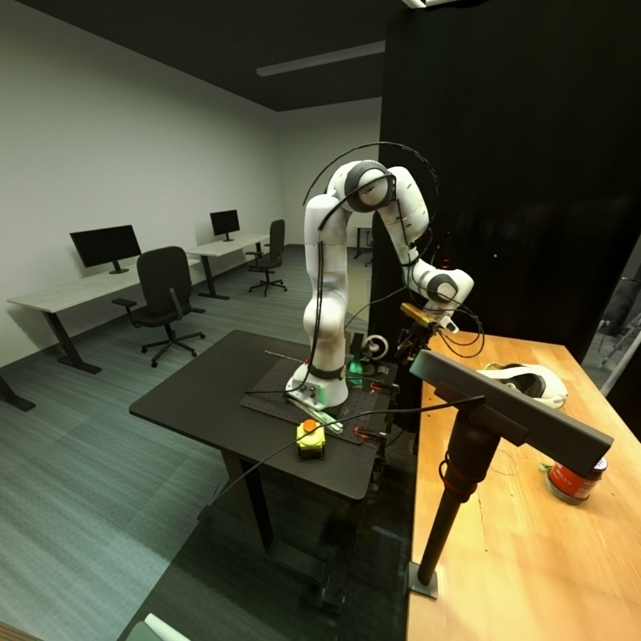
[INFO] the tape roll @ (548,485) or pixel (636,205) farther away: pixel (636,205)
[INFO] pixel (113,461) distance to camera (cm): 168.9
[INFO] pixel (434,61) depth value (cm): 96.1
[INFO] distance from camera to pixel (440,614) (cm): 46.9
